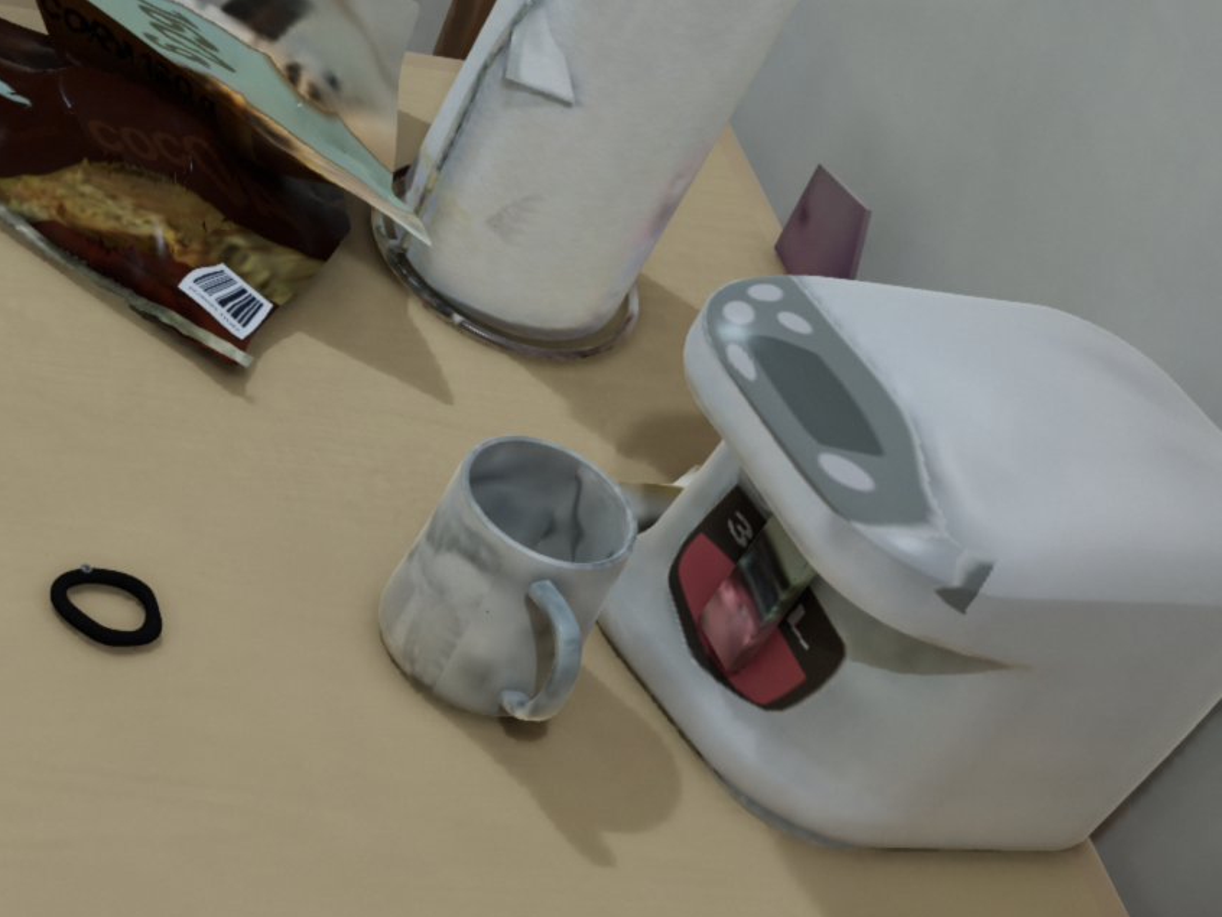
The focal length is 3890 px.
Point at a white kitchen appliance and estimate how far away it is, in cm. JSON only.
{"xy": [891, 550], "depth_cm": 177.3}
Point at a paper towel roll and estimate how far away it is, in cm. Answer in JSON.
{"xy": [603, 163], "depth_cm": 206.0}
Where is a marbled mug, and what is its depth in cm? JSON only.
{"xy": [509, 507], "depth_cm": 193.2}
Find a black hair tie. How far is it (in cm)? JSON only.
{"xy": [80, 620], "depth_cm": 182.5}
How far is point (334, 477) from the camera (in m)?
1.992
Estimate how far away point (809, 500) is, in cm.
179.3
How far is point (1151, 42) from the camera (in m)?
2.084
